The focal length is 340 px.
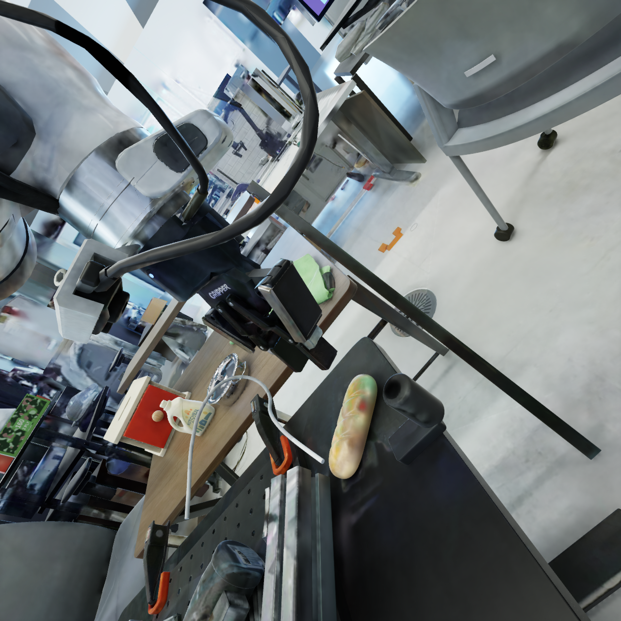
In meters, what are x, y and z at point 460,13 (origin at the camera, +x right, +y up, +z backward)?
(0.286, 0.565, -0.647)

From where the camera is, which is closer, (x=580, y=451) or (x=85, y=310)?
(x=85, y=310)

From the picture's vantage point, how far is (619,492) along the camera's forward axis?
68.8 cm

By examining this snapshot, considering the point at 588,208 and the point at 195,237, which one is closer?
the point at 195,237

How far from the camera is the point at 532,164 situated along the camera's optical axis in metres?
1.294

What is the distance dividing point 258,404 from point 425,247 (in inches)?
52.47

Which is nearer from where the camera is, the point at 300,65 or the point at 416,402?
the point at 300,65

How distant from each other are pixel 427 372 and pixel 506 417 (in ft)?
1.020

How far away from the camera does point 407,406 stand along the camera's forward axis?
9.67 inches

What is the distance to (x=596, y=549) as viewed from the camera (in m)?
0.657

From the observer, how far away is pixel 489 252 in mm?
1251

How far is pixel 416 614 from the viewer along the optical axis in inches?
8.60

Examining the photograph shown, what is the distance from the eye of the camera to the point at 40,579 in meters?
1.238

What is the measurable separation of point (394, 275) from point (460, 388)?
0.696 m

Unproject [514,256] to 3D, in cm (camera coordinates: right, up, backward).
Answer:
(69.4, 18.2, -115.6)

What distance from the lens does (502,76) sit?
2.331 feet

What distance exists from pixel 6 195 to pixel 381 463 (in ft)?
1.046
